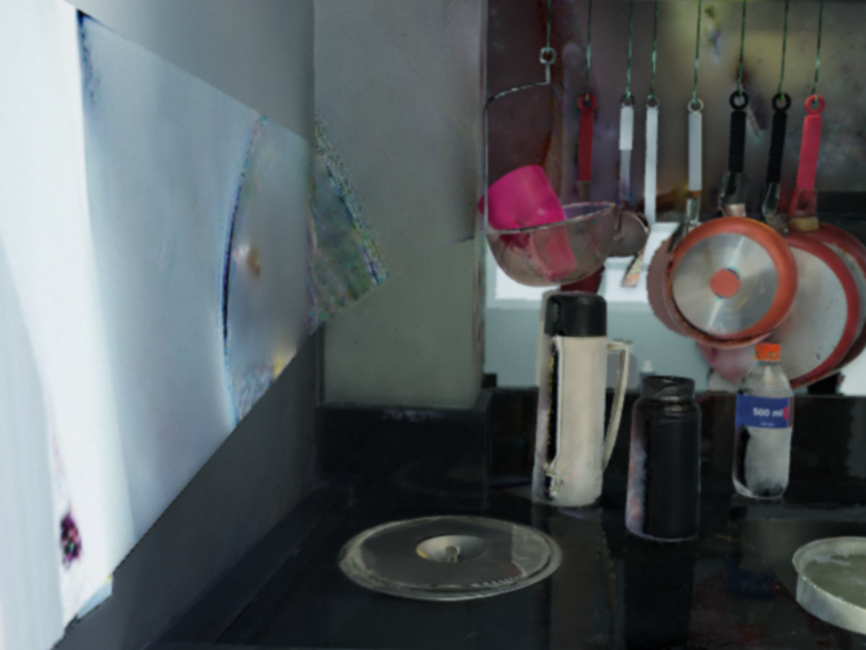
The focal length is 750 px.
Operator: Distance between the red frying pan at (853, 256) and the cylindrical container at (670, 446) please
Report lengths in inches. Roughly is fine.
Robot: roughly 16 inches
Operator: Distance between the large mesh strainer at (552, 262) and the clear bottle at (761, 448) please
Report lengths in inches. Roughly is fine.
Robot: roughly 14 inches
Operator: Grasp planning: width of the cylindrical container at (670, 446)? Report lengths in inches. Roughly is fine.
Robot: About 3 inches, judging by the image.
Operator: How about the clear bottle at (761, 448), does it exceed 2 inches across? Write 1 for yes and 0 for no.
Robot: 1
